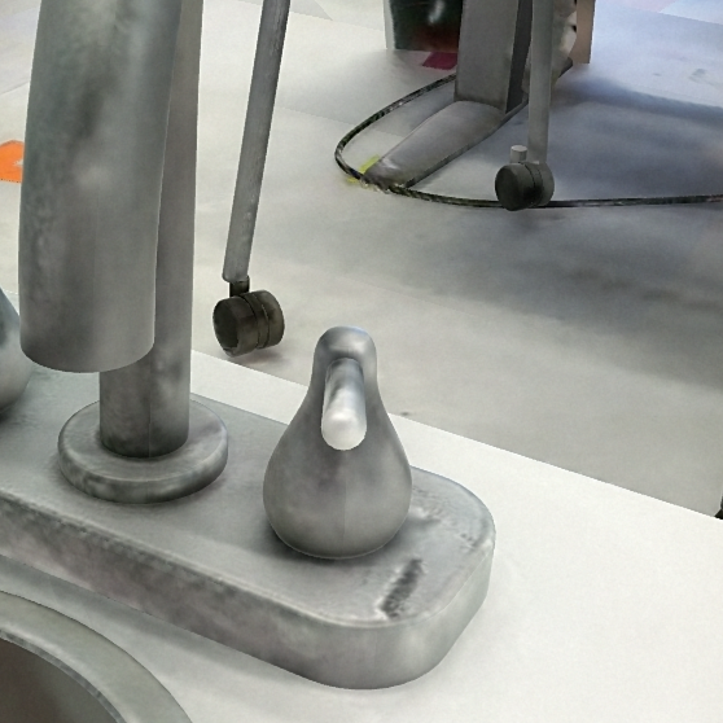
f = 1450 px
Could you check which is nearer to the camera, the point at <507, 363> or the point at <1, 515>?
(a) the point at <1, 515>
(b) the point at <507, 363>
a
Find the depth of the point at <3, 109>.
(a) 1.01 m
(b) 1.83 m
b
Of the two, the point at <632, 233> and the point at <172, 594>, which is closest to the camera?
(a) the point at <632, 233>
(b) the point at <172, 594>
b
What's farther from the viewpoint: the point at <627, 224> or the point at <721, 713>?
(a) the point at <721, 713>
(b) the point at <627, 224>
b
